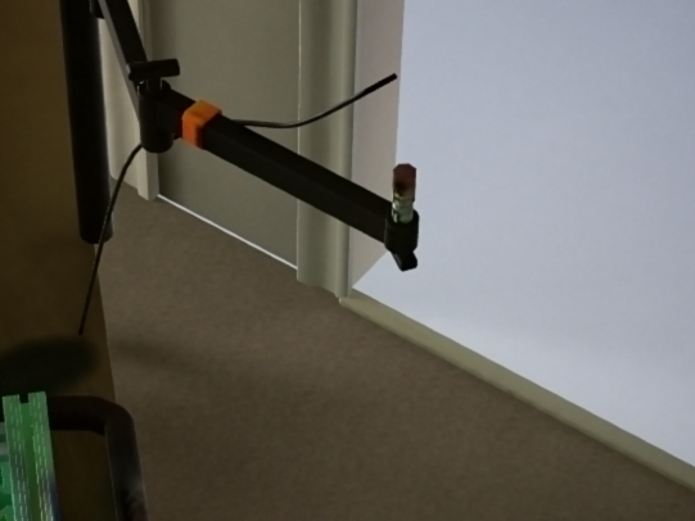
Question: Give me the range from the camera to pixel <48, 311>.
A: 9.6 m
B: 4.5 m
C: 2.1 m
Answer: C

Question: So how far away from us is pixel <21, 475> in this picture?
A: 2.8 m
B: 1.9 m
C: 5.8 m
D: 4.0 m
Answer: B

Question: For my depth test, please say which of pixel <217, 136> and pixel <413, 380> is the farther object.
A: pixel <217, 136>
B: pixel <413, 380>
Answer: B

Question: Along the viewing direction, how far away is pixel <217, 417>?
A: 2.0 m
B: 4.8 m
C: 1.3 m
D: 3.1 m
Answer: D

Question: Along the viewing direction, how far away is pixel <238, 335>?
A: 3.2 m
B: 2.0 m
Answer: A

